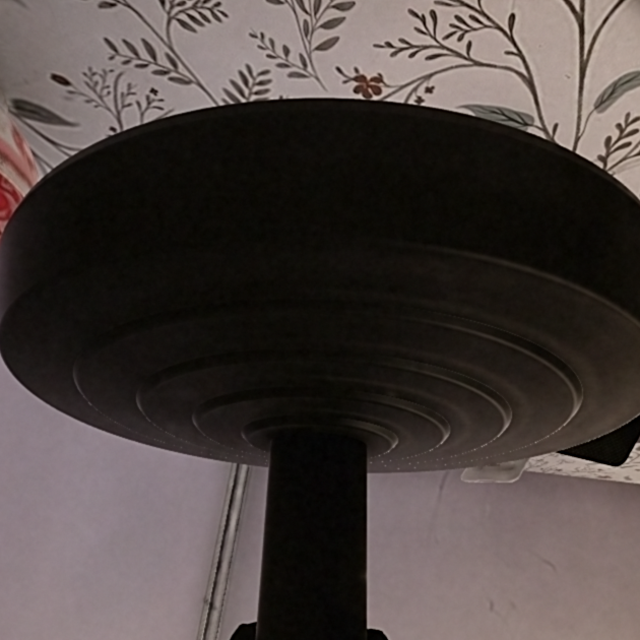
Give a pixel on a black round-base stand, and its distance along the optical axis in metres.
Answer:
[144, 249], 0.055 metres

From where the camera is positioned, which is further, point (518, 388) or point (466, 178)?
point (518, 388)

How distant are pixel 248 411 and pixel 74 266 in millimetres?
37

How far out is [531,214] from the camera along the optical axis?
56 millimetres

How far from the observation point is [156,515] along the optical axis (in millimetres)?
721

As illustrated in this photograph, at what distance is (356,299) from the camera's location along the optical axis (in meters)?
0.06

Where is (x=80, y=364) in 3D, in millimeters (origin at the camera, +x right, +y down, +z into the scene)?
(-36, 7, 80)

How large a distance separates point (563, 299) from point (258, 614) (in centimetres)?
6.4

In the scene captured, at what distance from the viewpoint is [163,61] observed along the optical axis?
0.775 feet

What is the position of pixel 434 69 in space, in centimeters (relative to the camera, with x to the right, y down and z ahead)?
(4.5, -10.0, 22.4)

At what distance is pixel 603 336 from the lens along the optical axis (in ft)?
0.22

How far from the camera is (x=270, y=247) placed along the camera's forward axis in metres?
0.05

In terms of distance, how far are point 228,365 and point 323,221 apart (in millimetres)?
29

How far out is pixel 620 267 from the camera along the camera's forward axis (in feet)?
0.20

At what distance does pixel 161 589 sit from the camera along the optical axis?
29.07 inches

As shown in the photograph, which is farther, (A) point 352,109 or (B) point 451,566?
(B) point 451,566

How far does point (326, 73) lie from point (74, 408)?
0.598ft

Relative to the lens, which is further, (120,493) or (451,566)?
(451,566)
